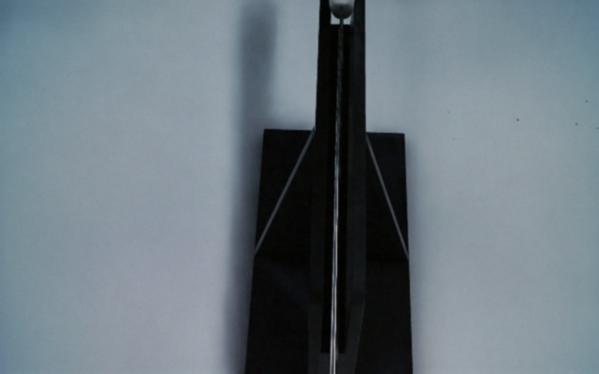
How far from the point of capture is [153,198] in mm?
461

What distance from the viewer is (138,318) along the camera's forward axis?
16.65 inches

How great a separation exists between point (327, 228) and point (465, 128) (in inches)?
6.22

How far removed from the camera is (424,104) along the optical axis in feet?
1.628

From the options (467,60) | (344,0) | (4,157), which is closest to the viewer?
(344,0)

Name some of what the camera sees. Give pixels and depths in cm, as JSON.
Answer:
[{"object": "knife", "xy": [344, 6], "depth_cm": 34.7}]

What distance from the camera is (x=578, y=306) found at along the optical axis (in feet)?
1.398

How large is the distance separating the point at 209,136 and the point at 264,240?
9.0 cm

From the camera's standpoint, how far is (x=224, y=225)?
45.2cm

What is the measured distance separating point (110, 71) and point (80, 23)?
45mm

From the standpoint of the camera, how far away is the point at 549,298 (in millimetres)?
428

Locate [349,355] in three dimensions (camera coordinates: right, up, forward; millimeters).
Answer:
(20, -67, 340)

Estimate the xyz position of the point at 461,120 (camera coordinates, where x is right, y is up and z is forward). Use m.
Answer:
(0.093, 0.038, 0.490)

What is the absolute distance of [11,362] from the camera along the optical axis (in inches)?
16.16

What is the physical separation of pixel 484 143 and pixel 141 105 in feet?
0.645

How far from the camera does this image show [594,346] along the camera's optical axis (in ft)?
1.360

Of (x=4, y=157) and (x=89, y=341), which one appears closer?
(x=89, y=341)

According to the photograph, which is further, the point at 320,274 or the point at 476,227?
the point at 476,227
